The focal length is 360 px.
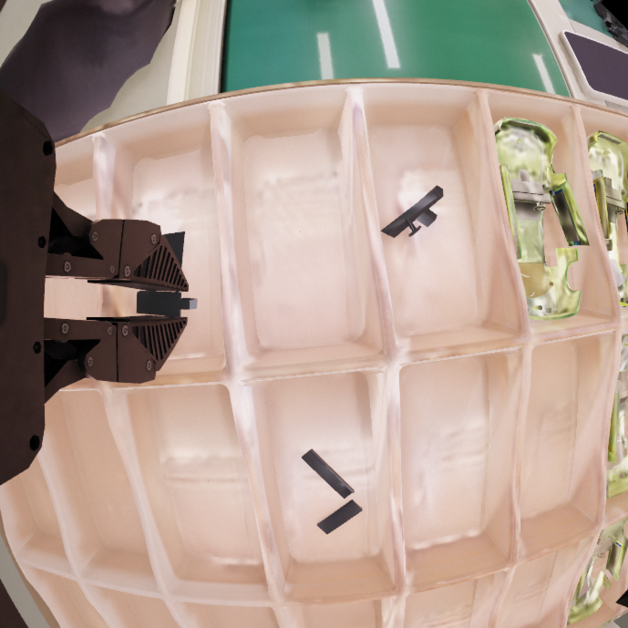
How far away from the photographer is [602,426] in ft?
0.592

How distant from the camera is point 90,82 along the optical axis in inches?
7.69

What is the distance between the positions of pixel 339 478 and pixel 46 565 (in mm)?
253

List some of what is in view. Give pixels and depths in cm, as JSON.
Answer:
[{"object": "smartphone", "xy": [625, 84], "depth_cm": 20.1}, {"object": "black rectangular bar", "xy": [322, 466], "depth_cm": 21.0}, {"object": "dark grey rectangular block", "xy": [166, 307], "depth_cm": 19.6}]

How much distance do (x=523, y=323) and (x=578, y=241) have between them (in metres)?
0.083

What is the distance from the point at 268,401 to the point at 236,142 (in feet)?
0.524

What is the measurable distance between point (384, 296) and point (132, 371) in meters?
0.123

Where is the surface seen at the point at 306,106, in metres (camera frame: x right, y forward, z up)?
(-0.005, 0.186, 0.122)

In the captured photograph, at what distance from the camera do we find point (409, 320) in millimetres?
211

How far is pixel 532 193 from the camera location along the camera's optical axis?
195 mm

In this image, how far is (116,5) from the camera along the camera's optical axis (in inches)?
6.87

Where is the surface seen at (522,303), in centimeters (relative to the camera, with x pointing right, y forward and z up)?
(11.3, 17.1, 0.6)

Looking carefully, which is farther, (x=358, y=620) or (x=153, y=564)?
(x=358, y=620)

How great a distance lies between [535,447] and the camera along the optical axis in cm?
21.0

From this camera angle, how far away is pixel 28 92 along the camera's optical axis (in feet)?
0.604

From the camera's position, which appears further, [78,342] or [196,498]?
[196,498]

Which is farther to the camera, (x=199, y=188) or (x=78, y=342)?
(x=199, y=188)

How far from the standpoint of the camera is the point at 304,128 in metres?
0.208
